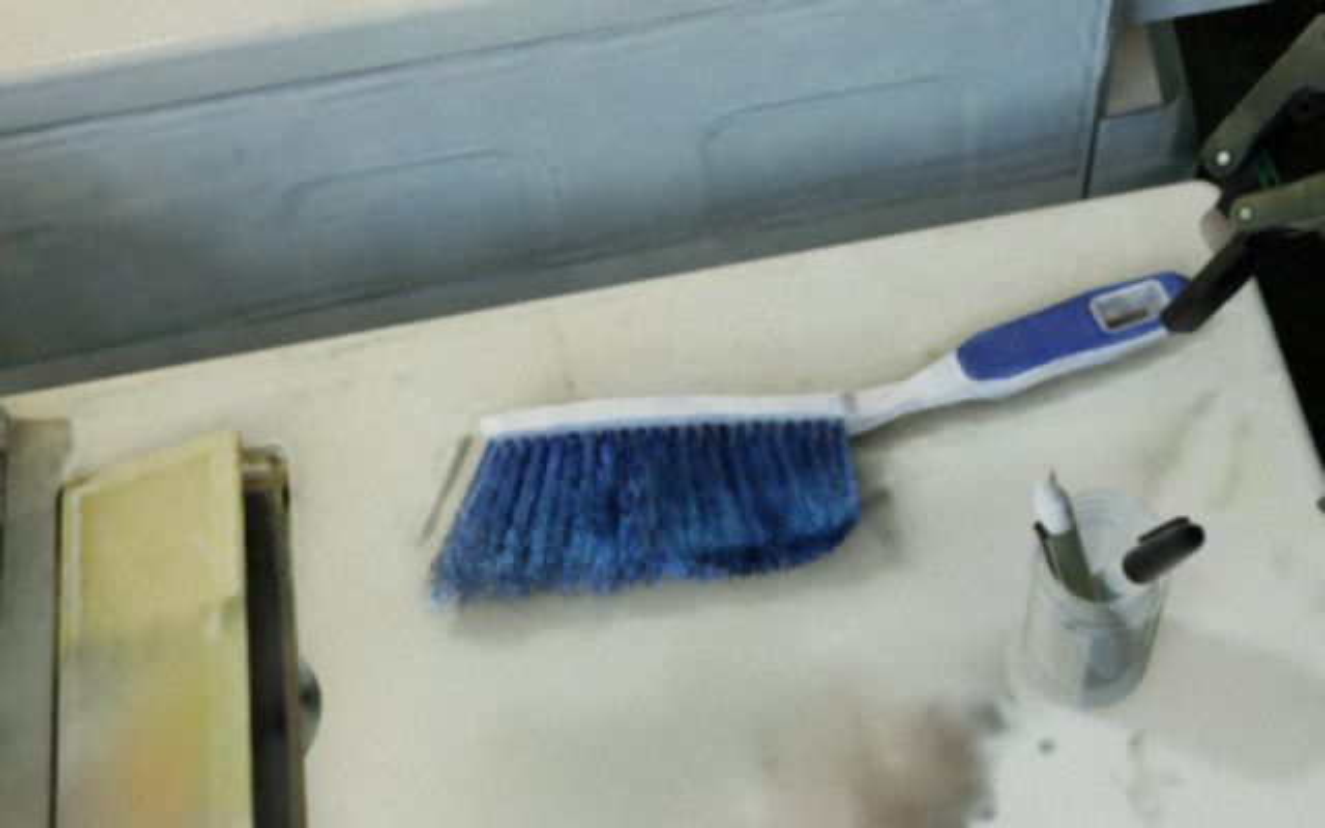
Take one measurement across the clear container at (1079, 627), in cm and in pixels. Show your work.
Real size: about 4.4 cm
Edges: (1027, 615), (1152, 645)
Size in pixels = sqrt((1152 - 1027)^2 + (645 - 615)^2) = 129 px
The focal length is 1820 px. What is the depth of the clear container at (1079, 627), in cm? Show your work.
Depth = focal length * real size / size in pixels = 1820 * 4.4 / 129 = 62.1 cm
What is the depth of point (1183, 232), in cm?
74.7
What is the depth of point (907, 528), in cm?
70.3
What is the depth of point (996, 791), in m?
0.654
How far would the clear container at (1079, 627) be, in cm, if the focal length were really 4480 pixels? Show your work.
Depth = focal length * real size / size in pixels = 4480 * 4.4 / 129 = 152.8 cm
